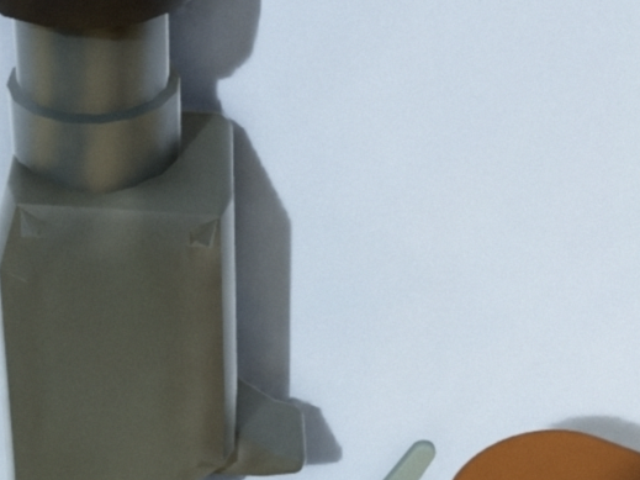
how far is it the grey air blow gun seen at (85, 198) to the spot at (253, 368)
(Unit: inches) 1.7 in
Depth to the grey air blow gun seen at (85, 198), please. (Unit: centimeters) 13.9 cm
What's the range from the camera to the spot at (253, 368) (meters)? 0.176 m
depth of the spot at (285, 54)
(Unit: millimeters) 153 mm
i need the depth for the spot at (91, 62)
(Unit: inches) 5.2 in
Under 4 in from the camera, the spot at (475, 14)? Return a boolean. False
